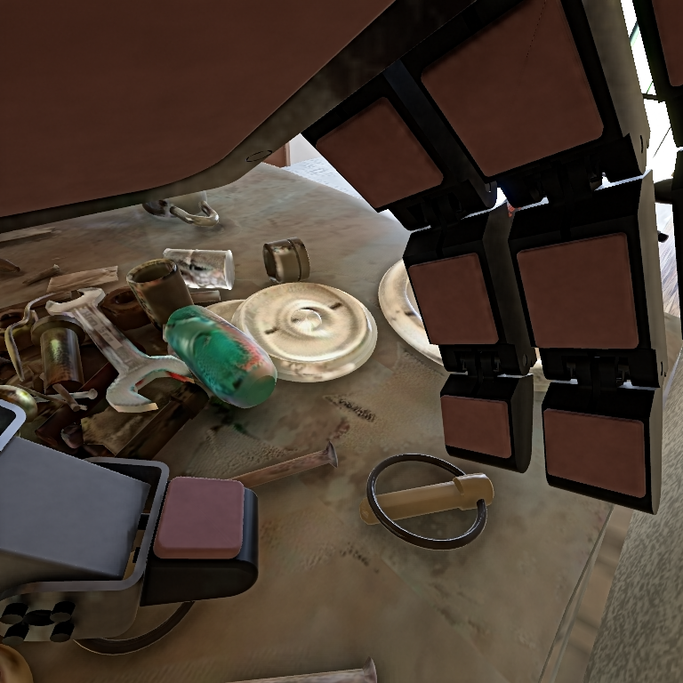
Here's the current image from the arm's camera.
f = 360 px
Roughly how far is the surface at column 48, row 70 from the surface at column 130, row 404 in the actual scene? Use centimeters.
approximately 16.4 centimeters
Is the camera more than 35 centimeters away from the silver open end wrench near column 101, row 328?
nope
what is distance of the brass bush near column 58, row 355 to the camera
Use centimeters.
approximately 19.1 centimeters
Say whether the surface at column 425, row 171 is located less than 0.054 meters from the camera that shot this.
nope
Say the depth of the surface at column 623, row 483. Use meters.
approximately 0.098 meters
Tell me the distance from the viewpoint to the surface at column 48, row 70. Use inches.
approximately 0.9 inches
